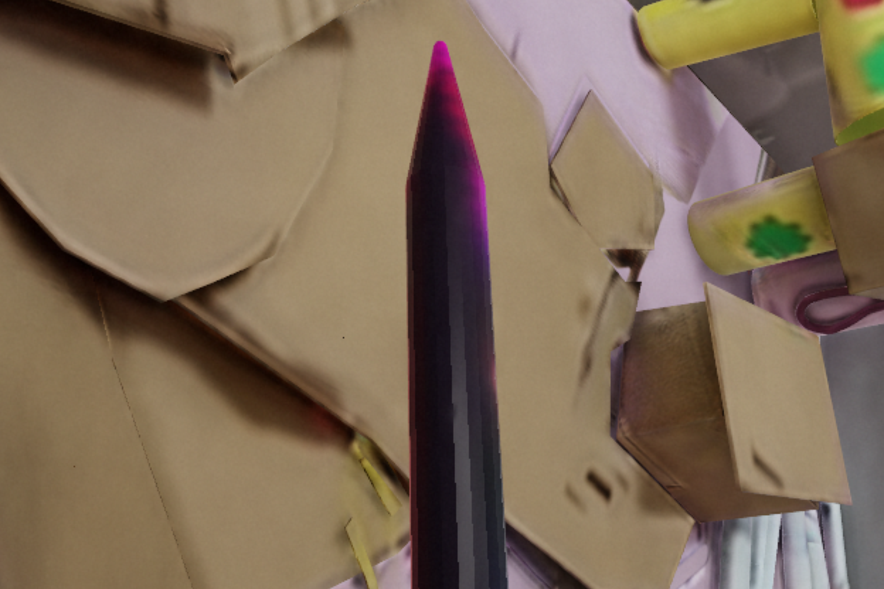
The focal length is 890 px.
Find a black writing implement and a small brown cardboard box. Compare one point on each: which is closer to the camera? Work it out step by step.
Black writing implement: pixel (441, 412), depth ≈ 10.6 cm
Small brown cardboard box: pixel (764, 391), depth ≈ 43.4 cm
Comparison: 10.6 < 43.4
Answer: black writing implement
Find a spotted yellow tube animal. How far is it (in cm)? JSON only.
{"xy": [881, 30], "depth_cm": 50.9}
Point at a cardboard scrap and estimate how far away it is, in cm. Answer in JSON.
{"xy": [598, 181], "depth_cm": 51.7}
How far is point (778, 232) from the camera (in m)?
0.55
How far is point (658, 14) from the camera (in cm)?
61.5
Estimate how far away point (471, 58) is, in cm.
45.8
